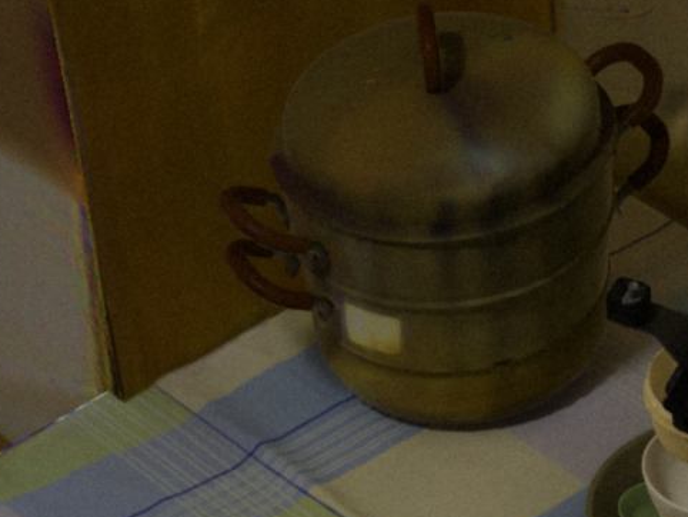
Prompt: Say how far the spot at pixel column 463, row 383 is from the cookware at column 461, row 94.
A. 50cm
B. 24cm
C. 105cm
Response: B. 24cm

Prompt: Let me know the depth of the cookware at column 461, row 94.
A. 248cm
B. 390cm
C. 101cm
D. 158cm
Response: A. 248cm

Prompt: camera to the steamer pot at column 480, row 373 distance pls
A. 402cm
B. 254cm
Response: B. 254cm

